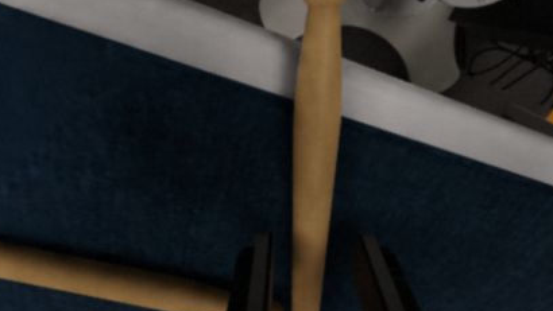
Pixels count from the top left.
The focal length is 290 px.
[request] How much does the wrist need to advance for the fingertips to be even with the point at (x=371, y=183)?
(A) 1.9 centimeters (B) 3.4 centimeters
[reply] (A)
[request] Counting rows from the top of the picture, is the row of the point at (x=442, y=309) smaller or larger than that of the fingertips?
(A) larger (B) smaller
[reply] (A)
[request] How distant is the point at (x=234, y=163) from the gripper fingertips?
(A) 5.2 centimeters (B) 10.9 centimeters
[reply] (A)
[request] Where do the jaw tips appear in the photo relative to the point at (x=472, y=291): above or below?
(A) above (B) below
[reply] (A)
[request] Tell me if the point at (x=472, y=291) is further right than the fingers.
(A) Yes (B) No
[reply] (A)
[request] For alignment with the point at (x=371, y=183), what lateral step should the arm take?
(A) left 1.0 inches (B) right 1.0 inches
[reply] (B)
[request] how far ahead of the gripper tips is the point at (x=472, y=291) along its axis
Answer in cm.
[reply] 1.8 centimeters
